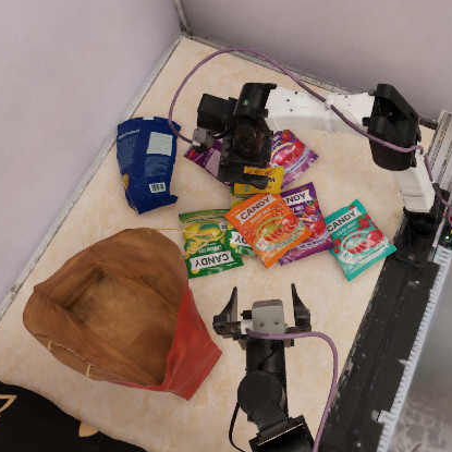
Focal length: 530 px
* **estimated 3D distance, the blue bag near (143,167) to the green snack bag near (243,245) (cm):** 28.9
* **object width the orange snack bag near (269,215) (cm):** 12.1
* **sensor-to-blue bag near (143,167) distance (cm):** 120.0
